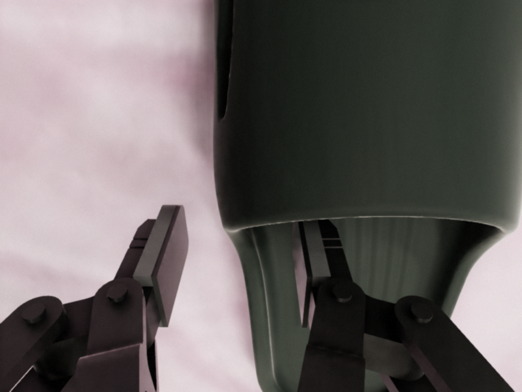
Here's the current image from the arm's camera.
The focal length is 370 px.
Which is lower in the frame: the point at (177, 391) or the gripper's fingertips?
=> The point at (177, 391).
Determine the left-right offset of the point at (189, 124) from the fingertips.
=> 2.2 centimeters left.
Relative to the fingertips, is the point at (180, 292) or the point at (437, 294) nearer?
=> The point at (180, 292).
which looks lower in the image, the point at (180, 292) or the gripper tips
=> The point at (180, 292).
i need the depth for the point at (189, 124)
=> 15.2 centimeters.
